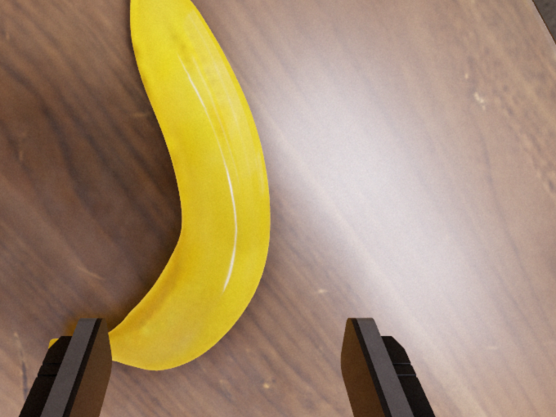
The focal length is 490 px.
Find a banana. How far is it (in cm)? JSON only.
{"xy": [196, 80], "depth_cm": 16.9}
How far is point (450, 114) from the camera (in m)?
0.20
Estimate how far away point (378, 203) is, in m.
0.21
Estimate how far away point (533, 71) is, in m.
0.20
